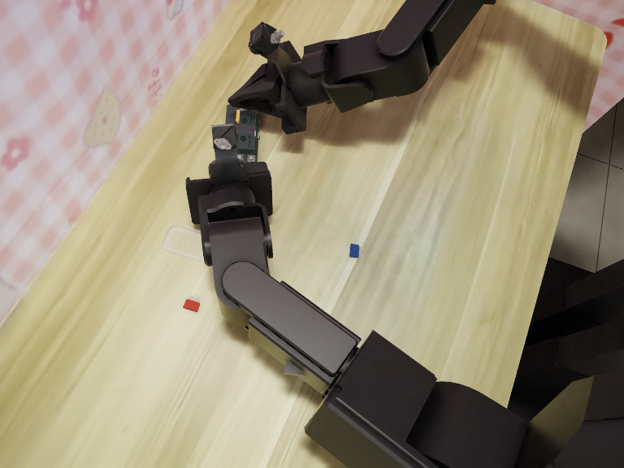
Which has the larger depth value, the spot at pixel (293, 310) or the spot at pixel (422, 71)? The spot at pixel (422, 71)
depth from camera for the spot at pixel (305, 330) About 0.489 m
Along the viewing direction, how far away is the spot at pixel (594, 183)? About 1.653 m
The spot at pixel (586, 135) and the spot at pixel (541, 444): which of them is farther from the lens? The spot at pixel (586, 135)
